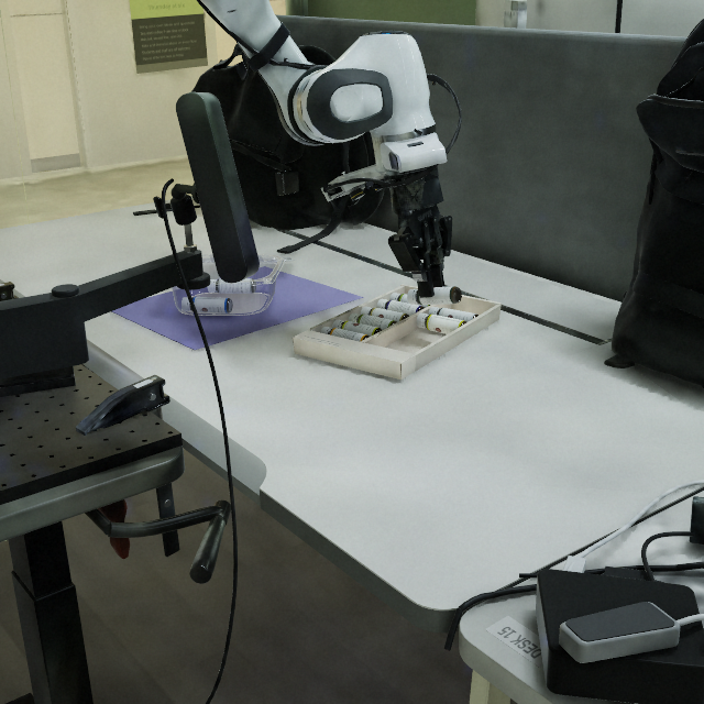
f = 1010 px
the white-labeled bottle seen at (448, 295) depth estimate = 1.40 m
farther object (the purple mat seen at (294, 295) | point (320, 448)) = the purple mat seen at (294, 295)
depth of the small grey block seen at (655, 630) = 0.74 m
the wooden tray seen at (402, 359) camera depth = 1.33 m
distance camera to point (450, 43) = 1.80 m
point (701, 656) camera depth = 0.74 m
depth reading for point (178, 392) = 1.32 m
sensor-to-point (261, 468) distance = 1.12 m
